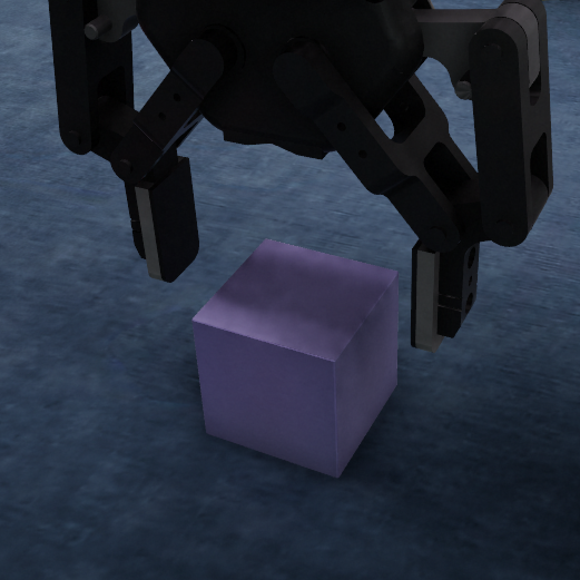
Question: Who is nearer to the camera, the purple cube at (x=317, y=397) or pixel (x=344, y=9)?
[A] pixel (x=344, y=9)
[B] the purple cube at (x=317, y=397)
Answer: [A] pixel (x=344, y=9)

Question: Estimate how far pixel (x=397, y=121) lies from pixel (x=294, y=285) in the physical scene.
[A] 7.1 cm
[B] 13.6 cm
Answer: [A] 7.1 cm

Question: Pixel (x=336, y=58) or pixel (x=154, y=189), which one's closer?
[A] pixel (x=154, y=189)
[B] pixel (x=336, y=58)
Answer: [B] pixel (x=336, y=58)

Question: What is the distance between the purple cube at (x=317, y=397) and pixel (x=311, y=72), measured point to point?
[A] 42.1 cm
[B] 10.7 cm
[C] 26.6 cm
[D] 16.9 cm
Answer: [B] 10.7 cm

